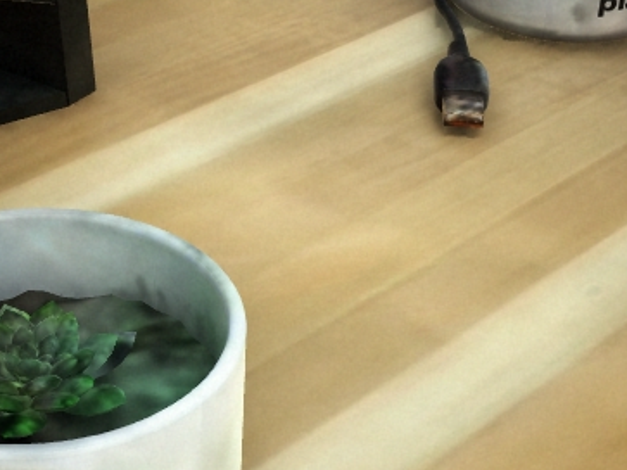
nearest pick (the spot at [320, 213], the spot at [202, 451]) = the spot at [202, 451]
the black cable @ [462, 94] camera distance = 49.3 centimetres
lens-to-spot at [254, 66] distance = 52.0 centimetres
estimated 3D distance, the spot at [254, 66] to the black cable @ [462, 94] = 7.1 centimetres
